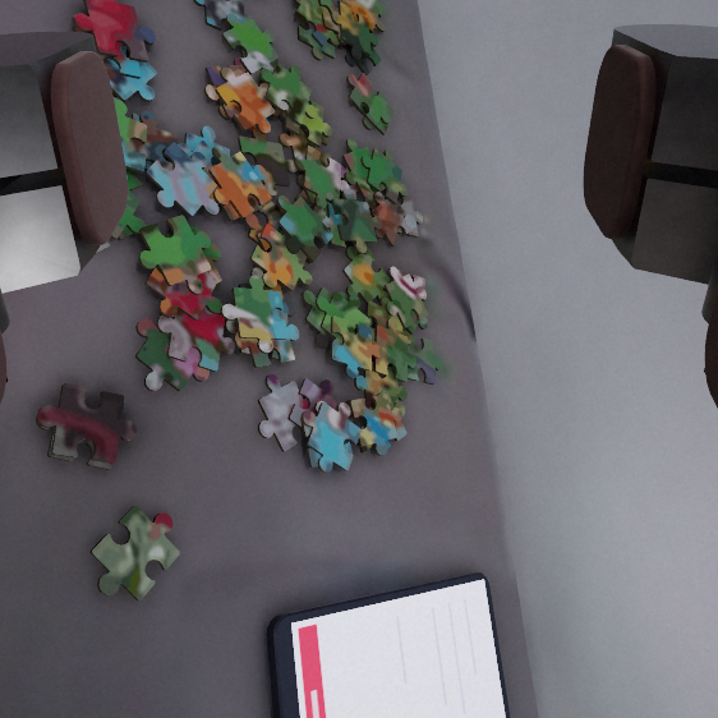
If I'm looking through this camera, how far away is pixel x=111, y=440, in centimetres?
27.2 cm
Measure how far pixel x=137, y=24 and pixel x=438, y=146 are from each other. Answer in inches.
8.7 in
